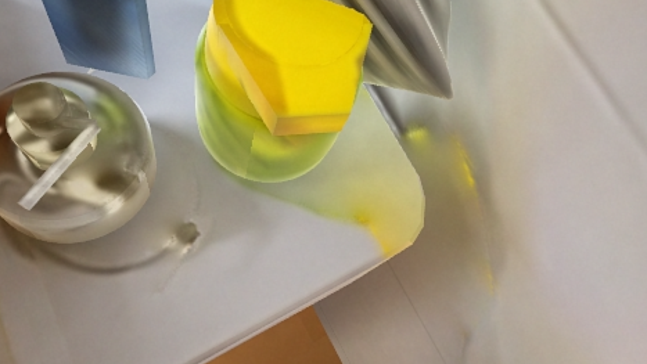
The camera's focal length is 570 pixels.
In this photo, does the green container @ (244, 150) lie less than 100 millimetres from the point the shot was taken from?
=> no
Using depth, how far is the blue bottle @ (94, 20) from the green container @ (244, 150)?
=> It comes to 89 millimetres.
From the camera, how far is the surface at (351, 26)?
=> Depth: 215 millimetres.
